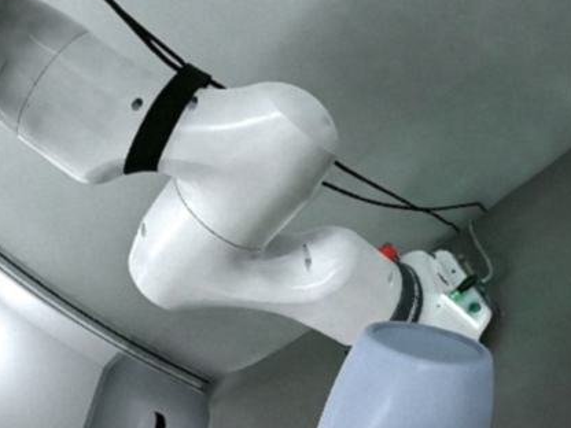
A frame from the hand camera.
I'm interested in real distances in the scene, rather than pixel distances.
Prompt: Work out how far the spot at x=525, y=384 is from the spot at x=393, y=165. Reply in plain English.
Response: approx 35.7 centimetres

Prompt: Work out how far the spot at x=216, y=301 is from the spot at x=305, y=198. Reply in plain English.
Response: approx 12.9 centimetres

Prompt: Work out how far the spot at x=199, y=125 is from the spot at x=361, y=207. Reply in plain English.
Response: approx 38.1 centimetres

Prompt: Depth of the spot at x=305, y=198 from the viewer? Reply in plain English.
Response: Looks like 32.5 centimetres.

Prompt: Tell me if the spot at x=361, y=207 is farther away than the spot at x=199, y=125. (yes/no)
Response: Yes

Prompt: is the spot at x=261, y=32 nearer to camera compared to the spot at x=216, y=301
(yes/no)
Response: No

